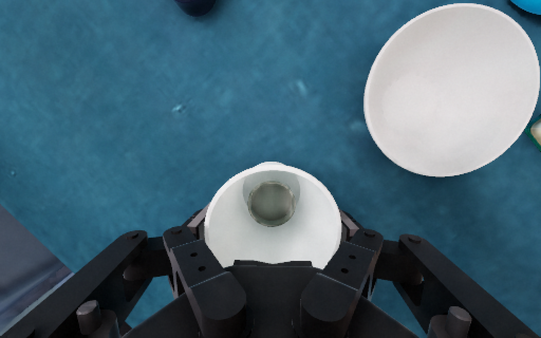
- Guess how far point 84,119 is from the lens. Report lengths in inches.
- About 8.8 in.
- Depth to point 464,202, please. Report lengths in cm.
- About 21.6 cm.
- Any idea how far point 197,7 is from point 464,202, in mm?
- About 309 mm.
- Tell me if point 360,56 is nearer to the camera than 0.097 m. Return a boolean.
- False
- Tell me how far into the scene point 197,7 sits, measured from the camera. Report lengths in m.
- About 0.186 m.
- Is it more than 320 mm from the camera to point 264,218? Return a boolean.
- False
